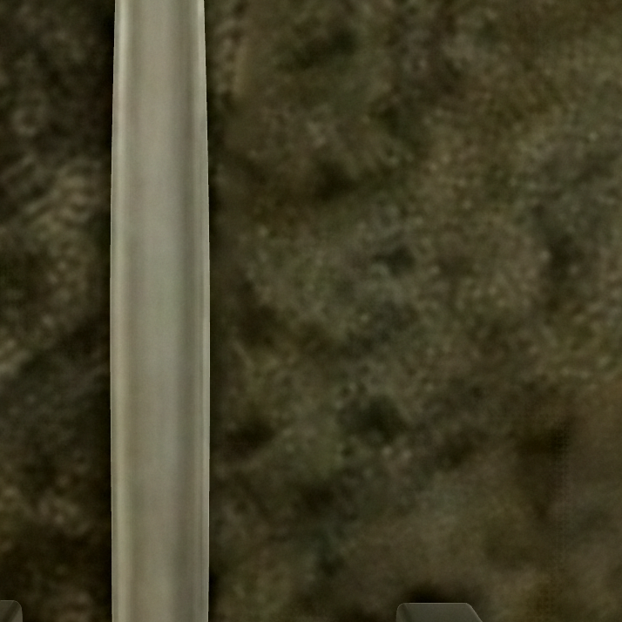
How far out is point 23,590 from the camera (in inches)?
5.93

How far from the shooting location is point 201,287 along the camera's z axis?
0.15 meters

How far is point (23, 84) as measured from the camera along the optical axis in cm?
14.9

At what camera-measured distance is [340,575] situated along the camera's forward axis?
0.15 metres

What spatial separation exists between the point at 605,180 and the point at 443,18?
26 millimetres

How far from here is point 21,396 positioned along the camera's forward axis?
0.15 m

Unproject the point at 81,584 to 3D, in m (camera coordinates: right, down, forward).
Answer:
(-0.026, 0.030, 0.151)

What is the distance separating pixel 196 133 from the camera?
0.15 m

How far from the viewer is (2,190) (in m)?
0.15

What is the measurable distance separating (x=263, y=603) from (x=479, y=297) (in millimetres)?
42

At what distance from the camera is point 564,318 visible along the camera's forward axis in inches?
6.05

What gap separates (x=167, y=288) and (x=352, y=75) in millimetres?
32

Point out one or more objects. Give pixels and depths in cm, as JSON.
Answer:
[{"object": "white plastic spoon", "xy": [168, 233], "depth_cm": 14.9}]

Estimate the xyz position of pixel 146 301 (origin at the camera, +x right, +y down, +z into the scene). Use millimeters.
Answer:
(-18, -1, 149)

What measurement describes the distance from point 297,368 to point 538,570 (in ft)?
0.12
